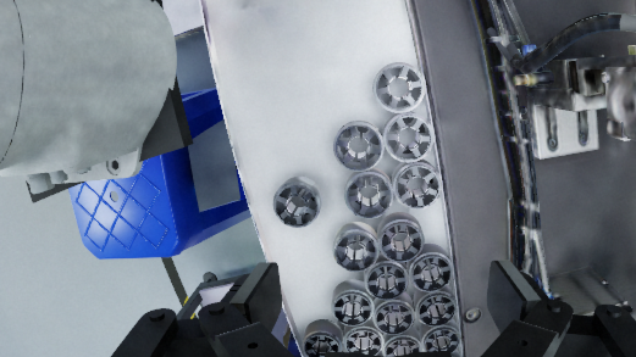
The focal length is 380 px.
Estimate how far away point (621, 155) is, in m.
0.27
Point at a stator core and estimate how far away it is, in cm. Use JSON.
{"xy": [394, 271], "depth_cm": 29.3}
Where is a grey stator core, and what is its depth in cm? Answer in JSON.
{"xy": [343, 141], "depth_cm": 25.8}
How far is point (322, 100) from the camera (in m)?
0.27
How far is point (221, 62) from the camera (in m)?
0.25
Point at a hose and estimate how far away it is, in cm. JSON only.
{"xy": [585, 26], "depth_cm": 12.2}
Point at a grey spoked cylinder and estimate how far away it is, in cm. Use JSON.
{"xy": [405, 96], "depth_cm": 24.6}
